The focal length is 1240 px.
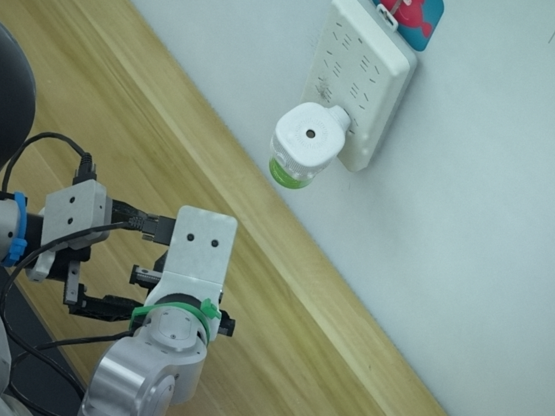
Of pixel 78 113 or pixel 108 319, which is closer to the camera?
pixel 108 319

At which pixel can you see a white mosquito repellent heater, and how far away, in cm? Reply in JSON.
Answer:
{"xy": [305, 157], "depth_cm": 106.4}

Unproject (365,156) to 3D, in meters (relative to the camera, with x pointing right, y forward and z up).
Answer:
(0.081, 1.131, 0.047)

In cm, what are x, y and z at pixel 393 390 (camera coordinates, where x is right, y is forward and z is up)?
(11.9, 126.5, -18.7)

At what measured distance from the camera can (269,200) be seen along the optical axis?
134.4 cm

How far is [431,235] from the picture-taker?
45.11 inches

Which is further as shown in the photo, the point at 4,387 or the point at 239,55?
the point at 239,55

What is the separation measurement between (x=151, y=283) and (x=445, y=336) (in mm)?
335

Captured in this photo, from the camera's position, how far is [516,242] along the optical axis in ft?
3.413

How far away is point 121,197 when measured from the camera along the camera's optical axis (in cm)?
130.8

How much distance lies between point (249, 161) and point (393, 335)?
248mm

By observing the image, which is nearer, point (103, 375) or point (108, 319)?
point (103, 375)

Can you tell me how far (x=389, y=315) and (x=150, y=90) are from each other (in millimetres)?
367

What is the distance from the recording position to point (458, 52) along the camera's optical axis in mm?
982

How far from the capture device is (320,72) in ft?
3.633

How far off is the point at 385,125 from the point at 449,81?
9.9 cm

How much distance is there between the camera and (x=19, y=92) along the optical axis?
2.151 feet

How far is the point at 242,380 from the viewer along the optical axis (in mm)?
1236
